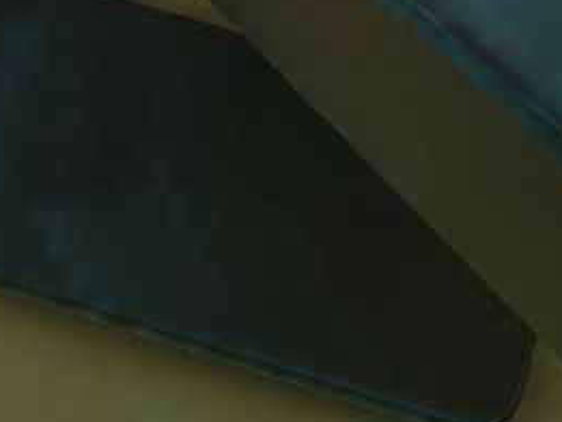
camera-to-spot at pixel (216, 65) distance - 36 centimetres
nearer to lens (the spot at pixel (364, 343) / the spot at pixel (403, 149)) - the spot at pixel (403, 149)
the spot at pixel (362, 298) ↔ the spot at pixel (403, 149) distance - 16 centimetres
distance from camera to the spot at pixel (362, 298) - 35 centimetres
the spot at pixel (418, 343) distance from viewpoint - 34 centimetres
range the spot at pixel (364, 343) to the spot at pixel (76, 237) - 6 centimetres
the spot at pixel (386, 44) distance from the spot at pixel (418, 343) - 19 centimetres
